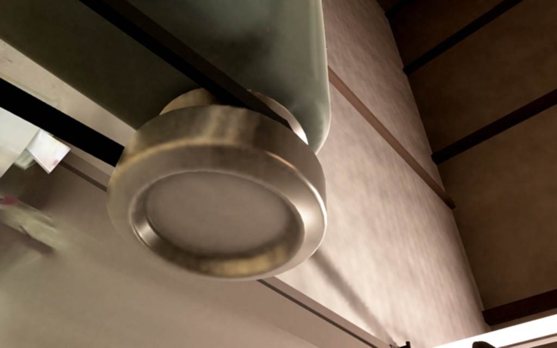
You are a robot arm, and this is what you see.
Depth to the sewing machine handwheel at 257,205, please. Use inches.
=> Around 6.1 in.
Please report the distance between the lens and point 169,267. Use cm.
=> Around 17.6 cm.
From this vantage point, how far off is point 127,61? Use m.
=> Around 0.171 m.
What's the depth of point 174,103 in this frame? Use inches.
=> Around 6.6 in.
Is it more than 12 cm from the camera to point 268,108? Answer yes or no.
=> Yes.
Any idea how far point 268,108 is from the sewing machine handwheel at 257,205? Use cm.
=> Around 3.9 cm.
